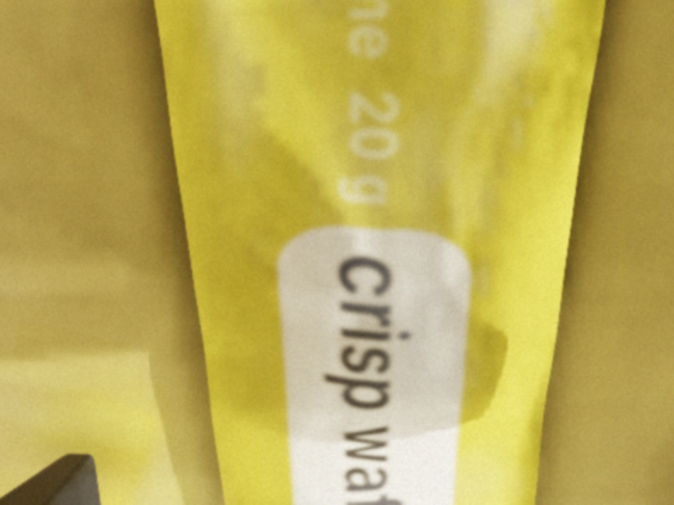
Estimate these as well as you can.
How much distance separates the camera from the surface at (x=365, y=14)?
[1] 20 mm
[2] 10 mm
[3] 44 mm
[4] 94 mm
[4] 94 mm
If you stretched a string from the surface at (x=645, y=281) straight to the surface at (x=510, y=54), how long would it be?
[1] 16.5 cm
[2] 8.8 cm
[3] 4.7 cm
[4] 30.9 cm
[3] 4.7 cm
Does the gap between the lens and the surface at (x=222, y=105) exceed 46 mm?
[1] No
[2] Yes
[2] Yes
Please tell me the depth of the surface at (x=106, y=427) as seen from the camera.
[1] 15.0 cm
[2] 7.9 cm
[1] 15.0 cm
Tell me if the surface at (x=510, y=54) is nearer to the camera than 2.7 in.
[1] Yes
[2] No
[2] No
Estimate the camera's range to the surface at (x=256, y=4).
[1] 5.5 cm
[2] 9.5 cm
[2] 9.5 cm
